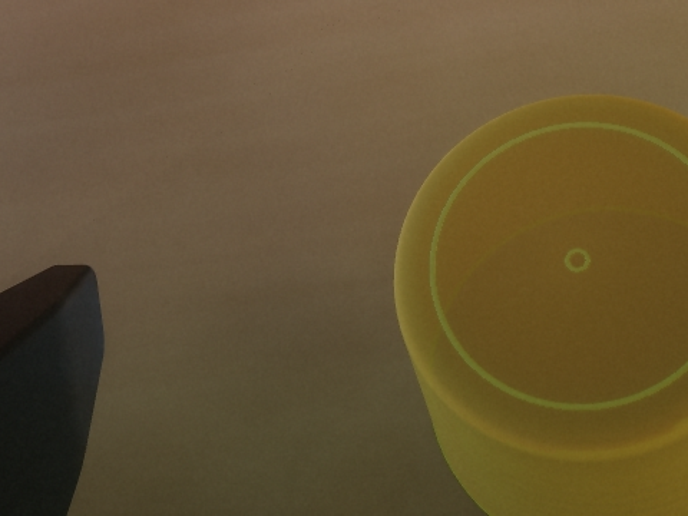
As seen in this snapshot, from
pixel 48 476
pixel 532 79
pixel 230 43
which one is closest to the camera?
pixel 48 476

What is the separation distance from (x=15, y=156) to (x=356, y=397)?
0.119 metres

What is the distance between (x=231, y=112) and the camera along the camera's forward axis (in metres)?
0.268

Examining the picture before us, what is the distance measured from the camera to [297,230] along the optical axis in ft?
0.828

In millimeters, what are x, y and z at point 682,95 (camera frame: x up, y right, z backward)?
(37, 77, -236)

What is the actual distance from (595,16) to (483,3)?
0.090 feet

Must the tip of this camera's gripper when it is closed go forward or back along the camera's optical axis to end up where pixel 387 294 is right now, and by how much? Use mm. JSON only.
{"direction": "forward", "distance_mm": 130}

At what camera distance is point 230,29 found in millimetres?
276

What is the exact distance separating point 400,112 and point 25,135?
105 mm

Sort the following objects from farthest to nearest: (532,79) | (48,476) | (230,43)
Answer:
(230,43) > (532,79) > (48,476)

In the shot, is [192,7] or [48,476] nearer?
[48,476]

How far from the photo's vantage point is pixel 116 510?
0.799 feet

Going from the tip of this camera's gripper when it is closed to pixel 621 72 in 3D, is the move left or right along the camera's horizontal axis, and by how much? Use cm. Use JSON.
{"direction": "right", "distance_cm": 5.5}

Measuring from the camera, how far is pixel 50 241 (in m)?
0.271

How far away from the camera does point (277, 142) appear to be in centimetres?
26.1

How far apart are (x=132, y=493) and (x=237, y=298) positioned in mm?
52

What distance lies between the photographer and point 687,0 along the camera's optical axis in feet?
0.795

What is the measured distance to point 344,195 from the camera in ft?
0.826

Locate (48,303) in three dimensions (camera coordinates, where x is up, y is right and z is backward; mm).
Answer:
(-4, -27, -94)

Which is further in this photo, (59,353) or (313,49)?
(313,49)

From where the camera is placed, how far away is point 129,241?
0.265 metres

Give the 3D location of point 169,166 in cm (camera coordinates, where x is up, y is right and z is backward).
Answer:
(2.3, -4.5, -26.8)

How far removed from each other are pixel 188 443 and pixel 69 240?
65 millimetres

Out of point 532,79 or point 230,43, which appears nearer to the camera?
point 532,79

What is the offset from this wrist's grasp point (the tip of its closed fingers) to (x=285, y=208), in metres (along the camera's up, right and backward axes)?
(0.017, -0.024, -0.144)

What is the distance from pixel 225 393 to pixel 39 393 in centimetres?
15.6

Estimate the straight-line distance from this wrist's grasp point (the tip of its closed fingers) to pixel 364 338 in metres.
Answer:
0.129
